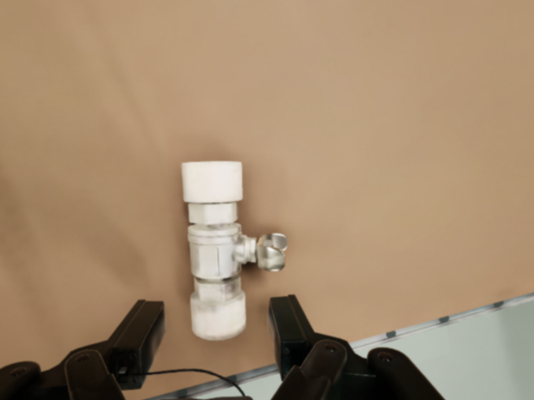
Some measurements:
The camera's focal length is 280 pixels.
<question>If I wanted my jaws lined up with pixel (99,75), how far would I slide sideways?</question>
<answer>left by 0.068 m</answer>
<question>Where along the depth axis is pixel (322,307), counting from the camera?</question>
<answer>approximately 0.196 m</answer>
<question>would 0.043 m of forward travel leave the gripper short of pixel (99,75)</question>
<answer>no</answer>
